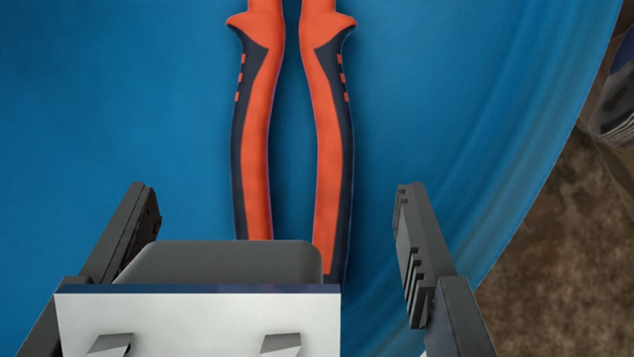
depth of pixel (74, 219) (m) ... 0.20
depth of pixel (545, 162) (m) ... 0.18
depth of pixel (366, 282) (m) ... 0.21
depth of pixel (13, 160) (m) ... 0.20
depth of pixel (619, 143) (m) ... 0.73
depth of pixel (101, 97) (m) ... 0.20
